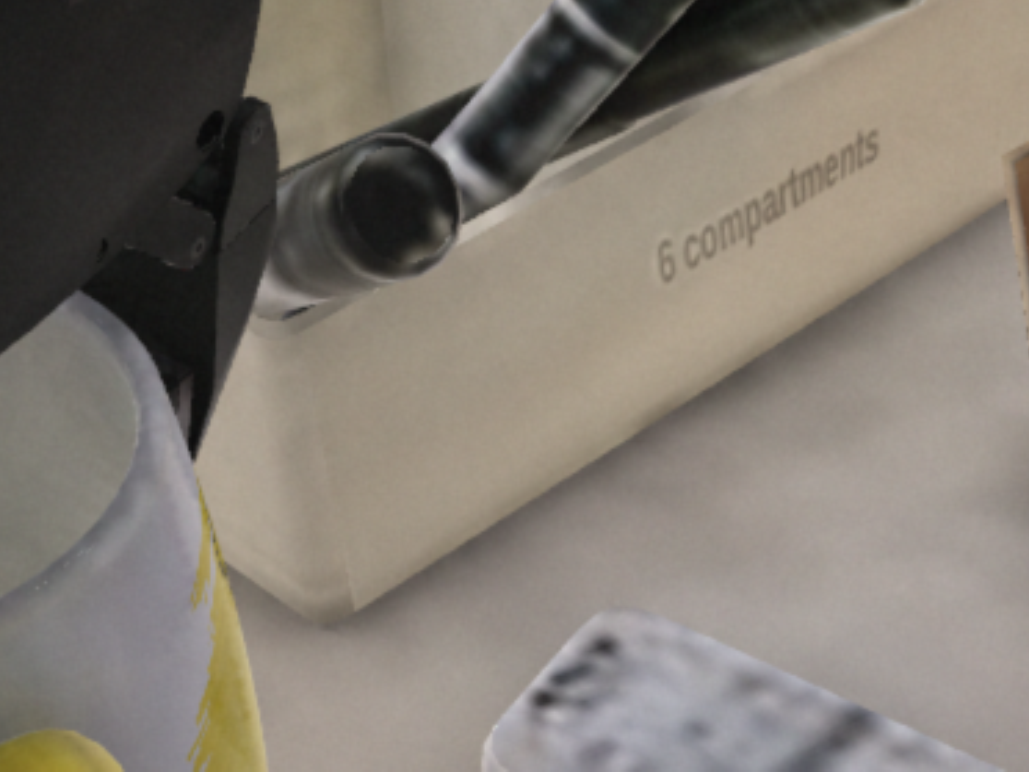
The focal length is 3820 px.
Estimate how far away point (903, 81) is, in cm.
68.7
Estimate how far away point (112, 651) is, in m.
0.438
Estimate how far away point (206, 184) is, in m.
0.474
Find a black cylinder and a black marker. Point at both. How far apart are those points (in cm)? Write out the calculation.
Black cylinder: at (582, 45), depth ≈ 62.1 cm
Black marker: at (358, 228), depth ≈ 57.0 cm
Offset across the image ≈ 4.3 cm
Depth offset = 62.1 − 57.0 = 5.1 cm
Straight-line distance = √(offset across the image² + depth offset²) = √(4.3² + 5.1²) = 6.7 cm
